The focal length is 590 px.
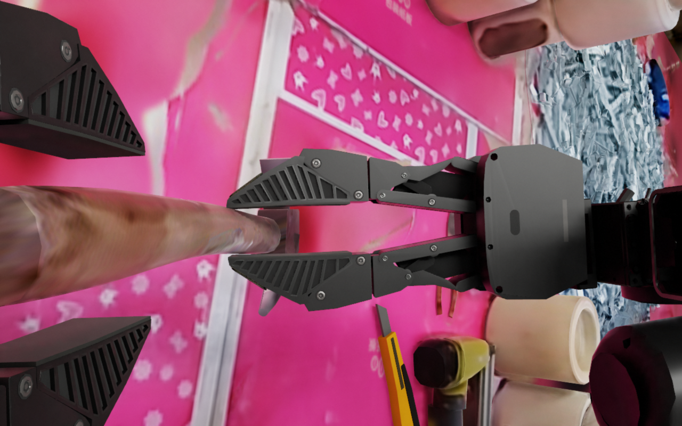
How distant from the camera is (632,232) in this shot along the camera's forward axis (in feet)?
0.946

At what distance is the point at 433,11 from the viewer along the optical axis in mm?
812

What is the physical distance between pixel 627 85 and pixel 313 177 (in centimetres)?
112.1

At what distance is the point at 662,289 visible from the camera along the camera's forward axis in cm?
25.8

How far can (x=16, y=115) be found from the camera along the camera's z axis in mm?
131

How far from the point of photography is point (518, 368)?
0.871m

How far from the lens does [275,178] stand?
0.308 meters

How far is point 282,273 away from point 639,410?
0.207 m

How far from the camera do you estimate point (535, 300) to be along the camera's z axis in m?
0.873

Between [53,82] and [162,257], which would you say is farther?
[162,257]

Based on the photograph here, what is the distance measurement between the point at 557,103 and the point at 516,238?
0.860m

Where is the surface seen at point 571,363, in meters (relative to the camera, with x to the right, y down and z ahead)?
(0.316, 0.206, 0.808)

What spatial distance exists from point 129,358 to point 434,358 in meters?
0.587

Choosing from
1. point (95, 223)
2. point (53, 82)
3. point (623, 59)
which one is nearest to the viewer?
point (53, 82)

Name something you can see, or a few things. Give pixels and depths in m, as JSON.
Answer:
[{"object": "yellow utility knife", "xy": [405, 408], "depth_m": 0.712}]

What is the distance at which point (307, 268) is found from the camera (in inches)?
12.11

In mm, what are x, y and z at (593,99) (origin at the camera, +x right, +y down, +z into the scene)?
(490, -221, 1146)

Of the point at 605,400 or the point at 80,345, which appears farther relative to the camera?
the point at 605,400
